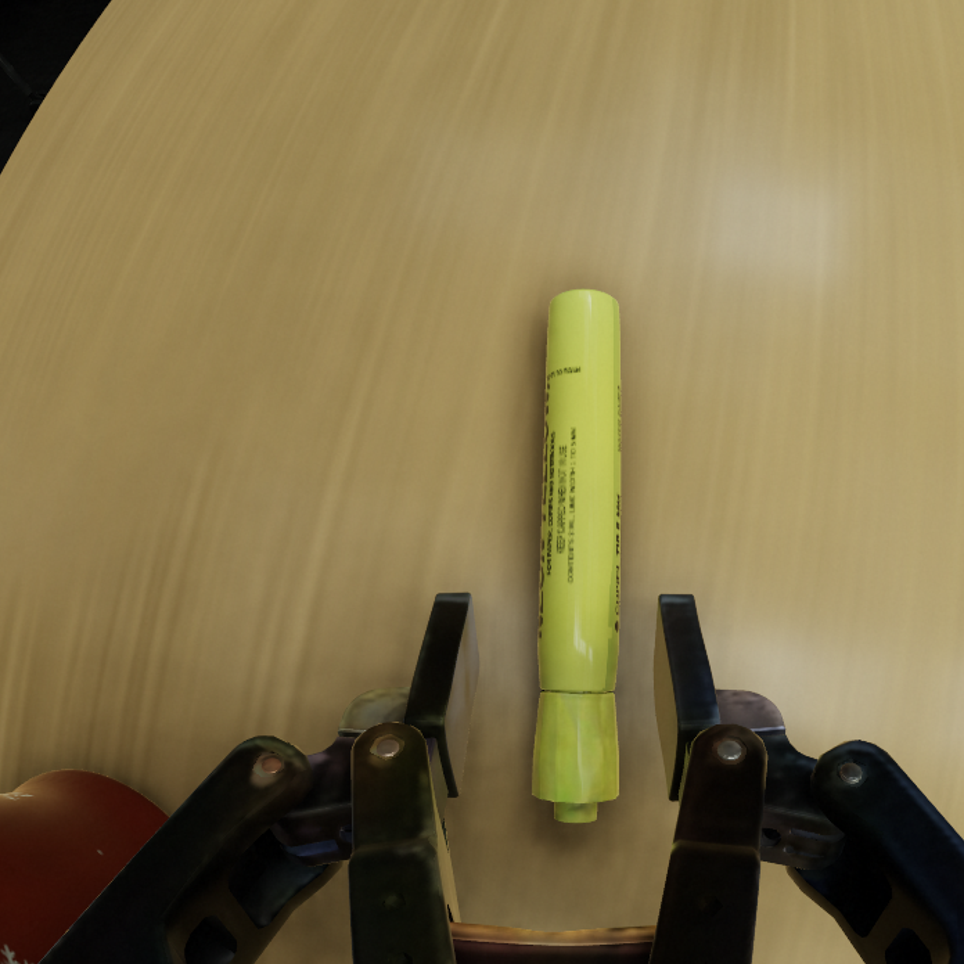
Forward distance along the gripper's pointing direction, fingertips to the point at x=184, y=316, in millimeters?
It's 72 millimeters.
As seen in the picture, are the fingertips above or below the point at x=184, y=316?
In the picture, the fingertips are below the point at x=184, y=316.
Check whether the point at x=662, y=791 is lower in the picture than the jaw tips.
Yes.
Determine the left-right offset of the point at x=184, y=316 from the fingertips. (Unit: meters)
Approximately 0.113 meters to the left.
